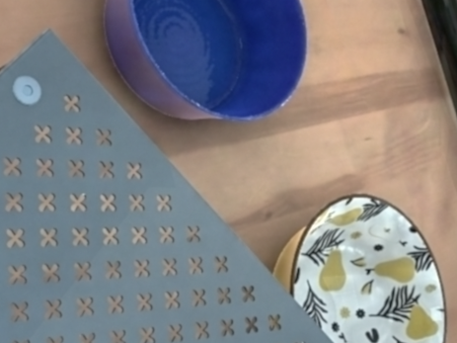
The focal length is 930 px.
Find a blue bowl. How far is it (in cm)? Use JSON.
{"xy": [203, 52], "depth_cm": 53.4}
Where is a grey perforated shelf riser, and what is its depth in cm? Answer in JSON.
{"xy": [47, 63], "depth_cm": 31.1}
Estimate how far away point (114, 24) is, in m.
0.478
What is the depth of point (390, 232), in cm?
54.0
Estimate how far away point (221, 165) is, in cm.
52.6
